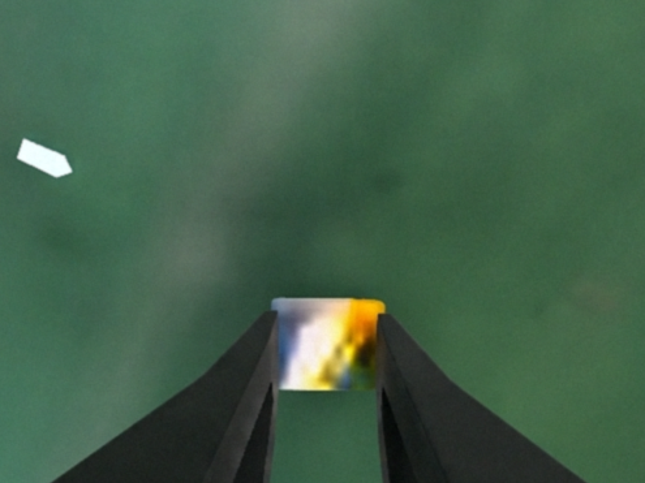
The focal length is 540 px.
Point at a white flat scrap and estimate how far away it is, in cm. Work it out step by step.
Position in the image: (42, 155)
Edge pixels: (19, 148), (72, 171)
Span in pixels = sqrt((72 - 19)^2 + (171 - 148)^2) = 58 px
Actual span ≈ 1.3 cm
Distance = focal length * actual span / span in pixels = 540 * 1.3 / 58 = 12.1 cm
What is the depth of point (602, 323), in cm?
14.4
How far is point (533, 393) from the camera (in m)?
0.150
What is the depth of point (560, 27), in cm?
12.2
